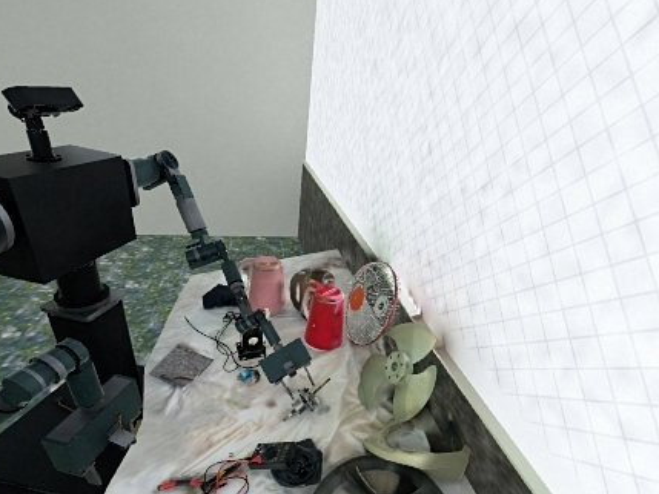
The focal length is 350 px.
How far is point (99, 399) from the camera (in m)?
0.610
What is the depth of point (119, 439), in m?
0.654
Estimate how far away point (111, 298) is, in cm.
109.7
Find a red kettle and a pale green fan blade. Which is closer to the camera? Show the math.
Red kettle: at (324, 324), depth ≈ 136.7 cm
Pale green fan blade: at (409, 404), depth ≈ 112.7 cm
Comparison: 112.7 < 136.7
Answer: pale green fan blade
